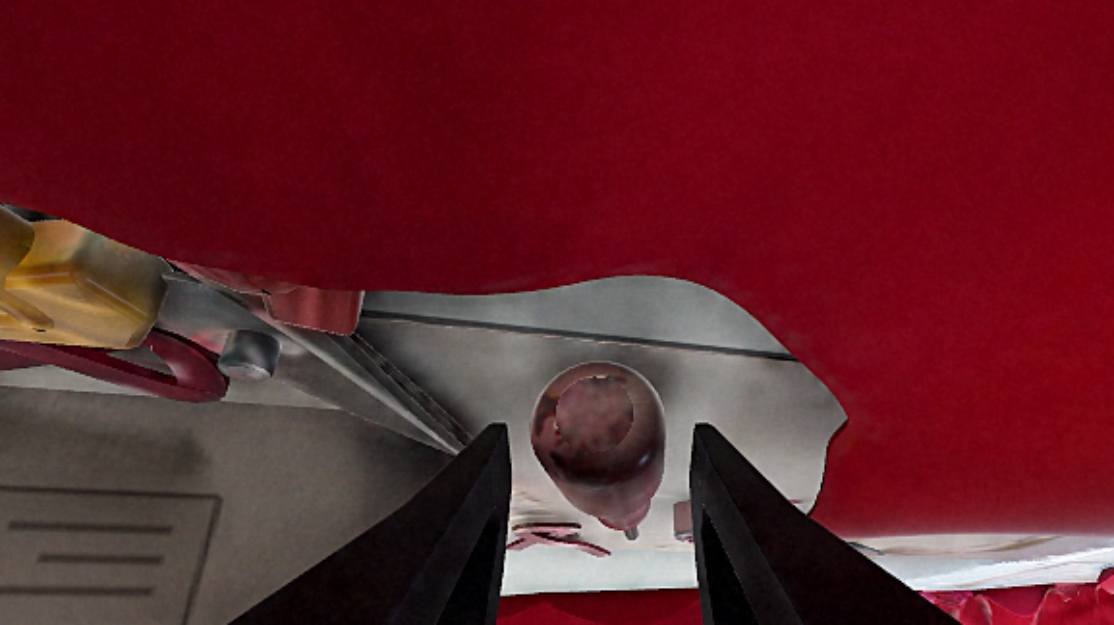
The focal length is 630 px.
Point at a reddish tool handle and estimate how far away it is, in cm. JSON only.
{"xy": [603, 419], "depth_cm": 9.5}
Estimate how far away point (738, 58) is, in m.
0.05
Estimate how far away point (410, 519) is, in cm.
7.4
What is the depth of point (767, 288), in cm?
7.2
